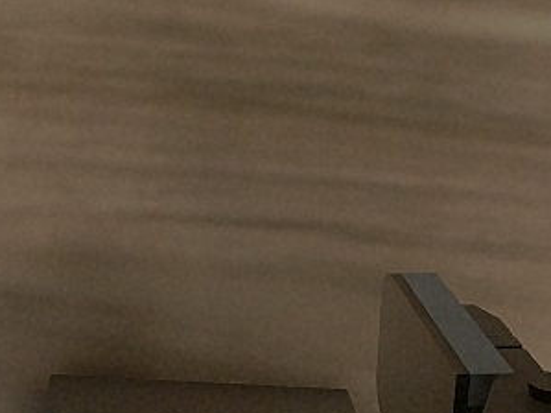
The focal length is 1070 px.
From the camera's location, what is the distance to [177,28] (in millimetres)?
219

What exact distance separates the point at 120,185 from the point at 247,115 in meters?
0.03

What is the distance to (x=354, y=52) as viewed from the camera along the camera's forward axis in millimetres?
225

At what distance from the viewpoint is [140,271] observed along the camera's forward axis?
0.23 m

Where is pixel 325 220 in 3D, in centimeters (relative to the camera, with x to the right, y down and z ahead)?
(1.1, 0.3, 23.4)

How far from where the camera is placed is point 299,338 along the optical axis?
0.790 ft

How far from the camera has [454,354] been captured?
0.13 m

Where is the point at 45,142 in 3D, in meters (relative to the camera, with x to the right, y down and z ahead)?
(-0.048, -0.013, 0.223)

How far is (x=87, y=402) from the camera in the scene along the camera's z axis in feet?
0.74

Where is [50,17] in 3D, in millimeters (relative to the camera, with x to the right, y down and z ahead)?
(-46, -38, 216)

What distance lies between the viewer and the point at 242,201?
0.23 m

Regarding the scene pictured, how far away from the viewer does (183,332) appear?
0.779 feet

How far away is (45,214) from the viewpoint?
0.23 m
